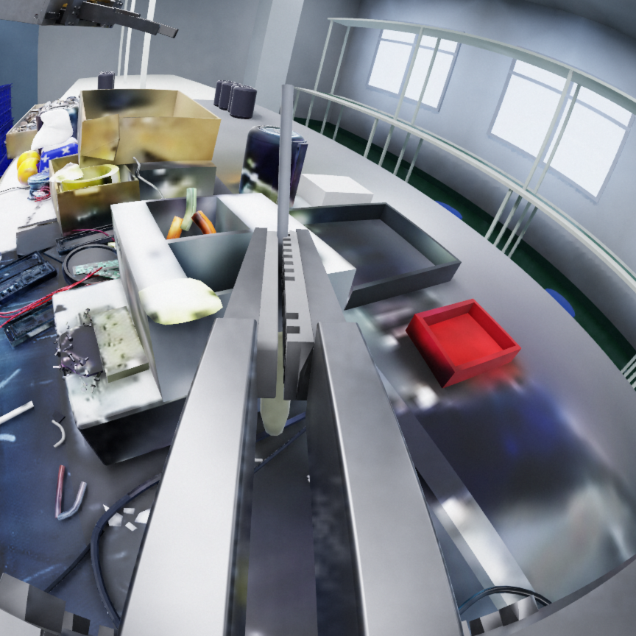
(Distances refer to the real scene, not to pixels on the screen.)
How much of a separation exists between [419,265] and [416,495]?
638 millimetres

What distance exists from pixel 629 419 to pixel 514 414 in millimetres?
429

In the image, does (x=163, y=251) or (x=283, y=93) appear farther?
(x=163, y=251)

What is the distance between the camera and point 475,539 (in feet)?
0.835

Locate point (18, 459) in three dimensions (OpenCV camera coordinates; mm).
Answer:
(-252, 125, 188)

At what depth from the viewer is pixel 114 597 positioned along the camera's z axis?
0.149 meters

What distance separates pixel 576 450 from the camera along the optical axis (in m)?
0.388

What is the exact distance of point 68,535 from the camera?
0.547ft

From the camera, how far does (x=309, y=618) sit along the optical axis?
0.600 feet

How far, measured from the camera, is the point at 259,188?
1.964 feet

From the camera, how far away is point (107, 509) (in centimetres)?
19.1

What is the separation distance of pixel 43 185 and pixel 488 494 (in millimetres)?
880

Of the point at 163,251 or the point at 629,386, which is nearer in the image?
the point at 163,251

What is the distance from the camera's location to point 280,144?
0.076 metres

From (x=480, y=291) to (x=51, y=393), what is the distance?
2.378ft

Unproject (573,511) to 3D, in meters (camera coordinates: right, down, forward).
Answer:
(0.349, 0.249, 0.307)

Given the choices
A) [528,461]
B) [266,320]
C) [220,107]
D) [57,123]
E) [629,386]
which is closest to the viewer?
[266,320]
